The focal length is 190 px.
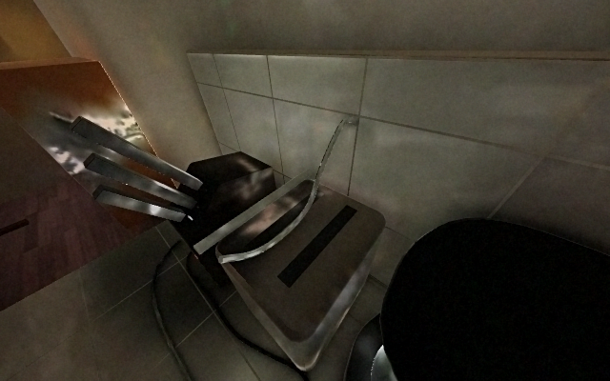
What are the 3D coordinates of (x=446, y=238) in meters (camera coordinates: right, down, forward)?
(0.116, 0.040, 0.154)

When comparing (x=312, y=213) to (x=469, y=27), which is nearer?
(x=469, y=27)

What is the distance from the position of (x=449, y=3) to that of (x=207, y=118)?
0.548 meters

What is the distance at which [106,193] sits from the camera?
0.199 m

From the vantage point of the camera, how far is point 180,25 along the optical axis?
38.3 centimetres

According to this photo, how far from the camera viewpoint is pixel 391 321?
0.367 ft

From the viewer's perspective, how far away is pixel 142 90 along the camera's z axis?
83.3 cm

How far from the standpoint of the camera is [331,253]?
20.3 cm

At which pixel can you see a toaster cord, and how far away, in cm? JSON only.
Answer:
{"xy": [237, 255], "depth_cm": 15.8}

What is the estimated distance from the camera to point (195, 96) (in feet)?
1.657

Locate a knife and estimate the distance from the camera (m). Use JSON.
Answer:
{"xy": [96, 136], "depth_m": 0.177}

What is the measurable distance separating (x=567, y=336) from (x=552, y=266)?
5.1 cm

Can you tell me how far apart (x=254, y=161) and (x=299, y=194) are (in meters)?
0.128

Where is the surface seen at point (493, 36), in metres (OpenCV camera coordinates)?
(0.135, -0.110, 0.134)

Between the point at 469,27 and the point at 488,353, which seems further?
the point at 469,27

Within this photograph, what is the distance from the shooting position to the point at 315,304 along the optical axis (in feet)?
0.550

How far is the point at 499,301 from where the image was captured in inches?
4.63

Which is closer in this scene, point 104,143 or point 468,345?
point 468,345

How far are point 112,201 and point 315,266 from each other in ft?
0.760
